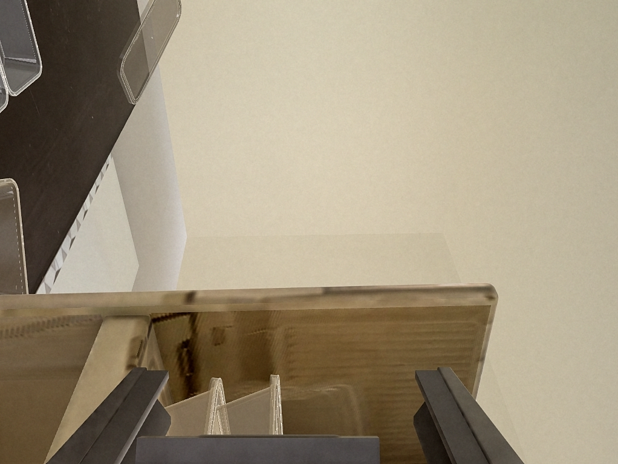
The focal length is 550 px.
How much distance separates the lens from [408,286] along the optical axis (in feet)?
1.286

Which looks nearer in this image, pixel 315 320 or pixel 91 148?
pixel 315 320

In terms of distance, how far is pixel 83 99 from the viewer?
3.400 ft

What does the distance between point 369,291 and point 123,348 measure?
17.0 cm

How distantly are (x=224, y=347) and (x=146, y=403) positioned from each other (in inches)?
9.93

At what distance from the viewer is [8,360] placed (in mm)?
417

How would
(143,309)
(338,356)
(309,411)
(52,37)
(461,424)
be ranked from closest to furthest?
1. (461,424)
2. (143,309)
3. (338,356)
4. (309,411)
5. (52,37)

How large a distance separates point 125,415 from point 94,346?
232 mm

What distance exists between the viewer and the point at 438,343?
16.00 inches

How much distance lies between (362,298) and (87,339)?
20.2 centimetres

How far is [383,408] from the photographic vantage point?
452mm

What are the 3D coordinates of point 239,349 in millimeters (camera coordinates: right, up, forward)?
(-51, -88, 411)

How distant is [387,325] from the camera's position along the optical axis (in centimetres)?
39.6

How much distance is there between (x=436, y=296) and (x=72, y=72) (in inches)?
33.72

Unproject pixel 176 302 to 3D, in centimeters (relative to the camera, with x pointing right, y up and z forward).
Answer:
(-9.2, -5.0, 38.8)

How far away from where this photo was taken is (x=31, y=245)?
0.819 metres

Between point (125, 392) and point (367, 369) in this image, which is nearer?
point (125, 392)

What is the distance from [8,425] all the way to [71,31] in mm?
755

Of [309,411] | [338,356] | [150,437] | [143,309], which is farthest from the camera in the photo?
[309,411]

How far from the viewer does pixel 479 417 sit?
15.1cm

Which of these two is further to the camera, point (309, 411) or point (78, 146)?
point (78, 146)

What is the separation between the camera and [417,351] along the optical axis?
16.19 inches

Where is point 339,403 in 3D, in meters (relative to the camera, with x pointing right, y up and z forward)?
(0.025, -0.138, 0.448)
